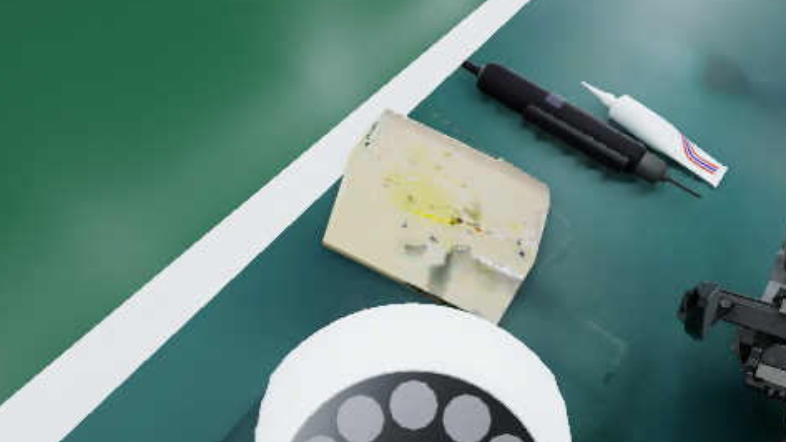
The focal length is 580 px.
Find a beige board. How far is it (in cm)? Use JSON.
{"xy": [474, 283], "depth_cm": 43.2}
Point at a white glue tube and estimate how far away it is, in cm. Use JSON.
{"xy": [703, 166], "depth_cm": 59.3}
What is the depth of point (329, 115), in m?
0.530
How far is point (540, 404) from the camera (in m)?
0.111
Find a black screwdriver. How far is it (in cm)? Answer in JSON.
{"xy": [524, 97], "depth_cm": 57.1}
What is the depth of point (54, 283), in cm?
36.5
